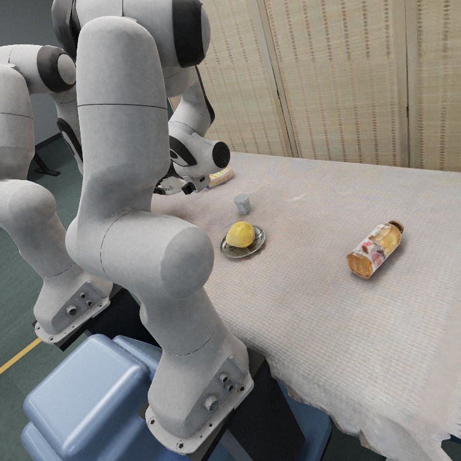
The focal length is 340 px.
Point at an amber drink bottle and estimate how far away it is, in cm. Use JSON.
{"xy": [377, 252], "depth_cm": 75.4}
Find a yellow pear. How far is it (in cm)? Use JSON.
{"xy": [241, 229], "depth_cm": 93.0}
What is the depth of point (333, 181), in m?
1.116
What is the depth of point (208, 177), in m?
1.039
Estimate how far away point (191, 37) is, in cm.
47.7
